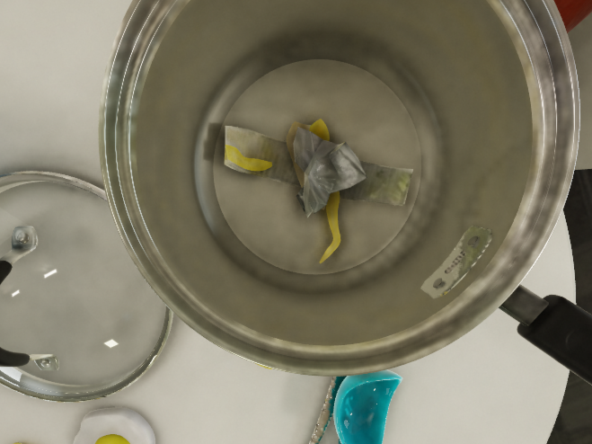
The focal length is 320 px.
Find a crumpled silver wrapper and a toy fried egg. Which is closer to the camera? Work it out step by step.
Crumpled silver wrapper: pixel (329, 170), depth: about 17.8 cm
Toy fried egg: pixel (112, 433), depth: about 25.0 cm
Comparison: 17.8 < 25.0
Closer: crumpled silver wrapper
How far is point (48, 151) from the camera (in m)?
0.214
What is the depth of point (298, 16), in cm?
16.7
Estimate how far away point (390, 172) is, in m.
0.209
